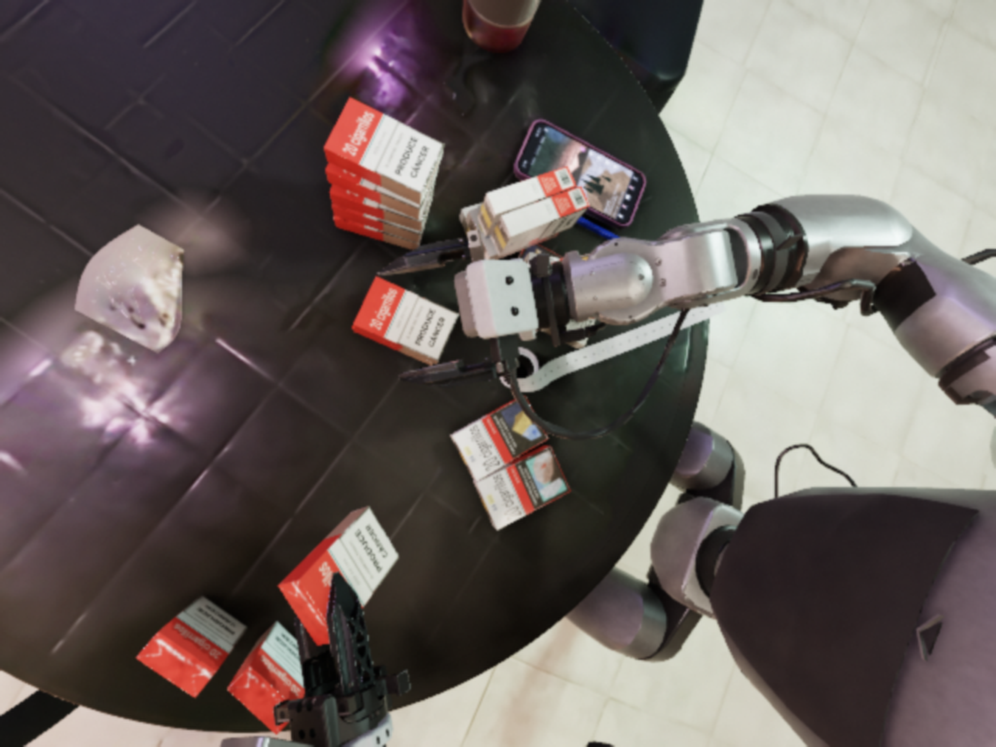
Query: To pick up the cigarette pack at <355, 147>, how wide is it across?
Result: 6cm or so.
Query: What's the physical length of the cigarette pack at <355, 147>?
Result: I make the cigarette pack at <355, 147> about 9cm.
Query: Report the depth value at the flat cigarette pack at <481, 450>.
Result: Approximately 51cm.
